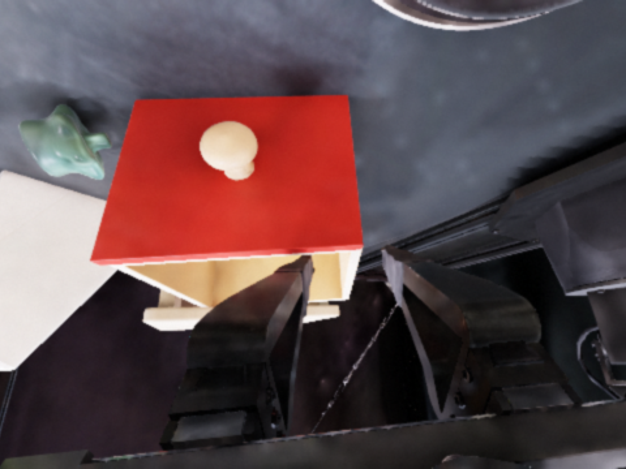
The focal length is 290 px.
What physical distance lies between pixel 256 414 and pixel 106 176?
0.800 feet

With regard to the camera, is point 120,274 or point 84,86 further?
point 120,274

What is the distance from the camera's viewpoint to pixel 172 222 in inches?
5.27

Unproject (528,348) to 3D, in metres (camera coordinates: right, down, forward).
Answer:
(0.056, 0.029, 0.068)

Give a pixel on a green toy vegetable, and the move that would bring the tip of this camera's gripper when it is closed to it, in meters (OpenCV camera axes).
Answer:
(64, 151), offset (-0.141, -0.052, 0.012)

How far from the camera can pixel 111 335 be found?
41.8 centimetres

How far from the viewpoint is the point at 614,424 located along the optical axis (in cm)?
5.5

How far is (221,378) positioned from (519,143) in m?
0.237

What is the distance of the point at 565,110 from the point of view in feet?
0.539

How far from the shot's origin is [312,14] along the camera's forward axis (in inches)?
4.77

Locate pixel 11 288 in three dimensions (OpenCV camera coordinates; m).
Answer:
(-0.201, 0.037, 0.226)

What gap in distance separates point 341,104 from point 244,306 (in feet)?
0.387

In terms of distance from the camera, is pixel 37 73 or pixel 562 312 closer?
pixel 37 73

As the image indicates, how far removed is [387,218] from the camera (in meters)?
0.332

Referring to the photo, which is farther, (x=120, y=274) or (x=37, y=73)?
(x=120, y=274)

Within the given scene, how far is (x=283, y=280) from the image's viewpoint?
11.4 centimetres

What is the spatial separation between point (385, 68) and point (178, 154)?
110mm

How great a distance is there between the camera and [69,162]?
169 millimetres
